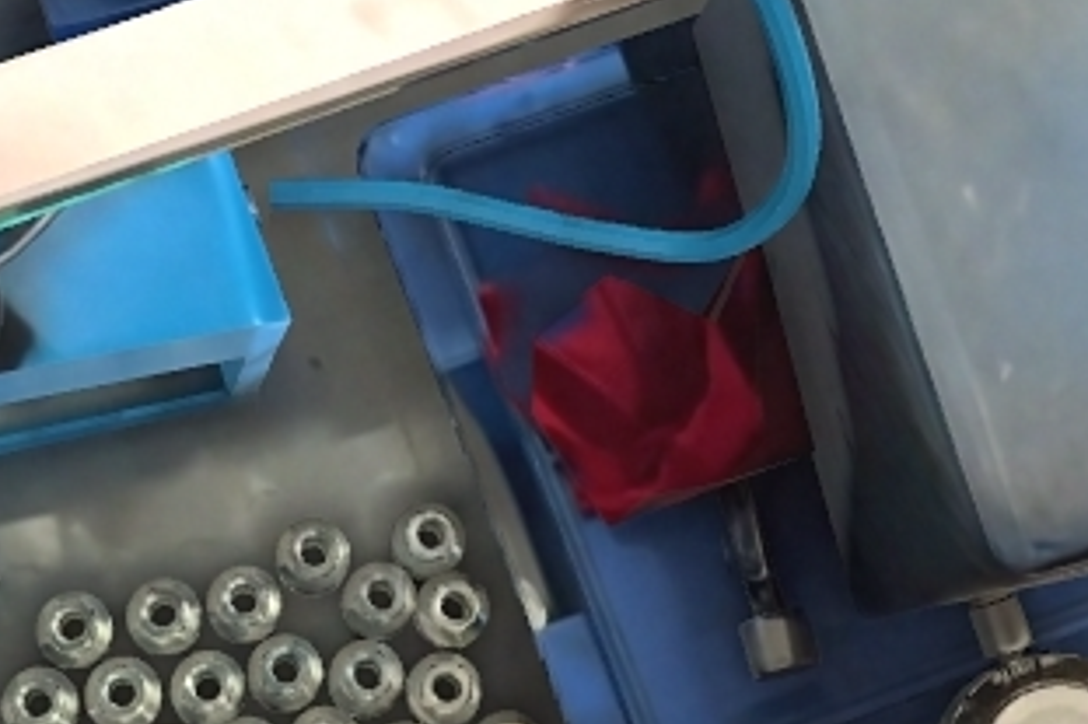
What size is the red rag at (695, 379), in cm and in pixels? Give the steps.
Actual span ≈ 9.8 cm
Endpoints: (539, 420), (790, 355)
Span in the image = √((790 − 539)² + (420 − 355)²) = 259 px
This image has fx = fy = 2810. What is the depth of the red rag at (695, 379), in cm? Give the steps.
Depth = focal length × actual span ÷ span in the image = 2810 × 9.8 ÷ 259 = 106.3 cm
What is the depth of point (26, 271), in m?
0.906
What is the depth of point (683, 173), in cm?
108.7
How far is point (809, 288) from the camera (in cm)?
101.5
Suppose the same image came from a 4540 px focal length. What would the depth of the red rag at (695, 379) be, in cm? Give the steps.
Depth = focal length × actual span ÷ span in the image = 4540 × 9.8 ÷ 259 = 171.8 cm
